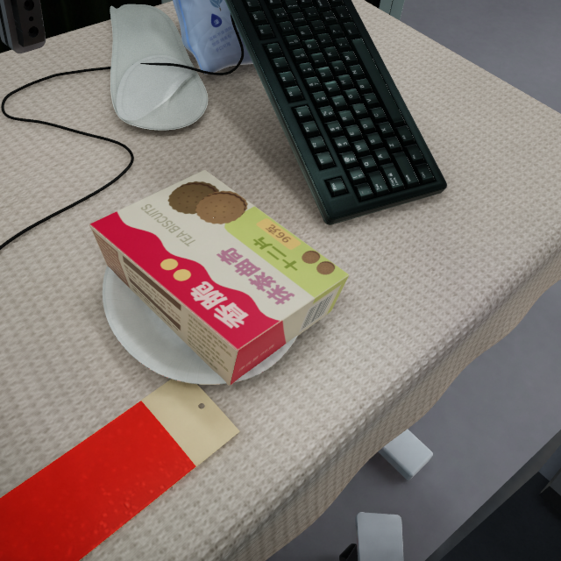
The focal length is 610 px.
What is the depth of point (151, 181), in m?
0.610
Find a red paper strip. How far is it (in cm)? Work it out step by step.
Location: (120, 486)
Edge pixels: (50, 462), (104, 540)
Span in pixels = sqrt((104 - 50)^2 + (540 - 462)^2) = 95 px
True span: about 6.8 cm
Depth = focal length * true span / span in pixels = 610 * 6.8 / 95 = 43.7 cm
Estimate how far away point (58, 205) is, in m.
0.581
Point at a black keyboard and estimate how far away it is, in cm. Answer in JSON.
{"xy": [367, 115], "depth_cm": 62.7}
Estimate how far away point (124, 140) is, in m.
0.645
